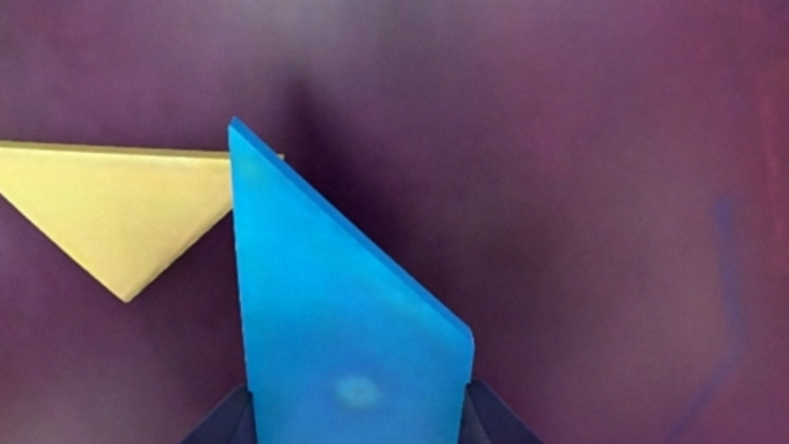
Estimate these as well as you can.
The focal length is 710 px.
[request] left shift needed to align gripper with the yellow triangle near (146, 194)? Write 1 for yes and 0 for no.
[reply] 1
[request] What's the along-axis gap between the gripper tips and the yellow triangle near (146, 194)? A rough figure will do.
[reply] Roughly 0.03 m.
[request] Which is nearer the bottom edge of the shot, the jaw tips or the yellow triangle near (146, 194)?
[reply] The jaw tips.
